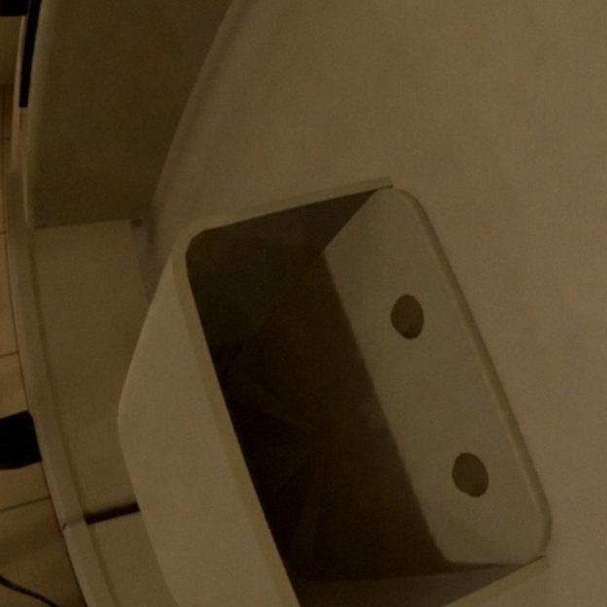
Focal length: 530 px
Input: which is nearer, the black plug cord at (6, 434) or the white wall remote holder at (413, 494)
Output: The white wall remote holder.
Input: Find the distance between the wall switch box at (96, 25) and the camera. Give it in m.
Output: Approximately 0.095 meters.
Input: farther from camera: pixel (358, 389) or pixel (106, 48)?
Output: Pixel (106, 48).
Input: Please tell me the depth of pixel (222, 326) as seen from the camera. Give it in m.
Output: Approximately 0.091 meters.
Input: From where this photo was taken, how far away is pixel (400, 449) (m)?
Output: Approximately 0.066 meters.
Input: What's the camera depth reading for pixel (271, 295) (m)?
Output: Approximately 0.086 meters.
